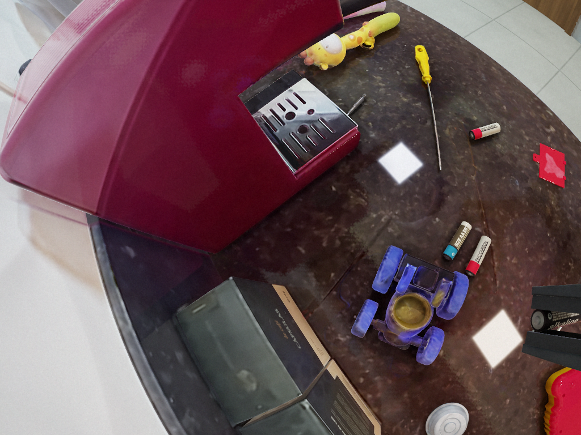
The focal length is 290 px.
**Question:** distance from camera to the yellow giraffe toy seen at <323, 58>, in cm? A rough figure will do. Return JSON.
**Answer:** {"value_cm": 39}

**Question:** What distance separates the red coffee machine seen at <143, 95> from the camera, in cm? A rough figure will do. Return JSON.
**Answer:** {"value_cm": 15}

**Question:** Please tell me the depth of the point at <251, 316> as seen from the camera. Use cm. A rough figure will do. Return JSON.
**Answer:** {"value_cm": 21}

**Question:** Could you work out the distance between the yellow giraffe toy seen at <323, 58> and the black box seen at <262, 335>, in cm? A rough figure will do. Return JSON.
**Answer:** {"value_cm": 39}

**Question:** Which of the two, the black box seen at <262, 335> or the blue toy car seen at <420, 300>, is further from the camera? Return JSON.
**Answer:** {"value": "blue toy car"}

**Question:** How far is the blue toy car seen at <420, 300> away from the point at <372, 28>, in cm? A rough figure will do. Return JSON.
**Answer:** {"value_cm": 43}

